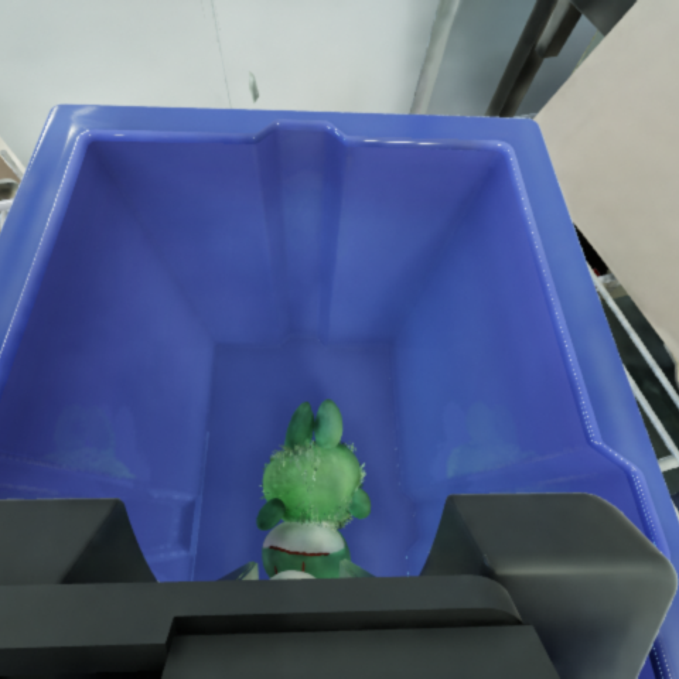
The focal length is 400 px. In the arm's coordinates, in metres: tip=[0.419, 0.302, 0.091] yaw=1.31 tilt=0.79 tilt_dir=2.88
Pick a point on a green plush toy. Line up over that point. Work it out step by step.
Green plush toy: pixel (310, 504)
Going straight down, the gripper lands at: (299, 569)
Gap right in the image ≈ 0.005 m
Gap up in the image ≈ 0.022 m
Image right, in the arm's axes = (cos(yaw), sin(yaw)) = (cos(1.31), sin(1.31)) = (0.258, 0.966)
Image up, in the arm's axes = (-sin(yaw), cos(yaw)) = (-0.966, 0.258)
Move = gap right * image right + gap up * image up = 0.005 * (0.258, 0.966) + 0.022 * (-0.966, 0.258) = (-0.020, 0.011) m
New position = tip + move = (0.419, 0.302) + (-0.020, 0.011) = (0.399, 0.313) m
Distance to move = sqrt((-0.020)^2 + 0.011^2) = 0.023 m
Already lined up (within 0.02 m)? 0.023 >= 0.02, so no
